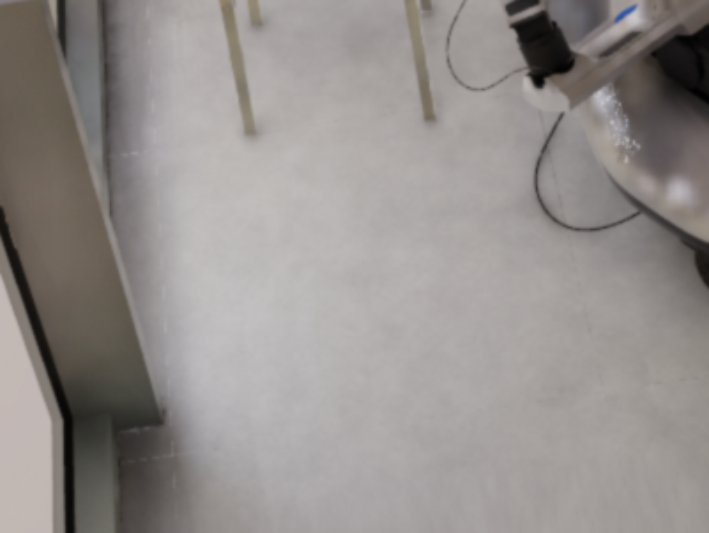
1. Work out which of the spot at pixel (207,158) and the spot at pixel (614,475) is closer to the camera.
The spot at pixel (614,475)
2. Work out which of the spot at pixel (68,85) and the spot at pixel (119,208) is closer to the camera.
The spot at pixel (68,85)
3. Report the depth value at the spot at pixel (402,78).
4.78 meters
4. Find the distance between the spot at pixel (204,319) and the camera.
4.41 meters
